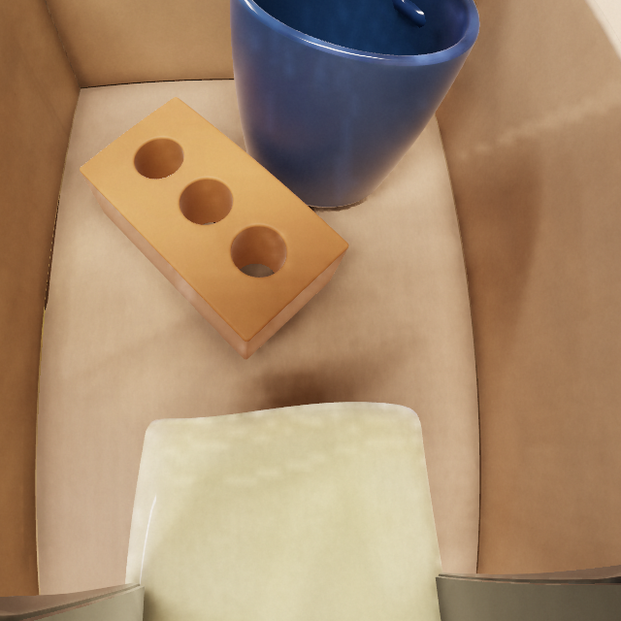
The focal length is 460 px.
How far left or right should I steer the arm to line up with the orange-brown block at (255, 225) in meters?
Answer:
left 0.005 metres
From the fingertips, how far forward (along the gripper axis) is the orange-brown block in meters?
Answer:
approximately 0.096 metres
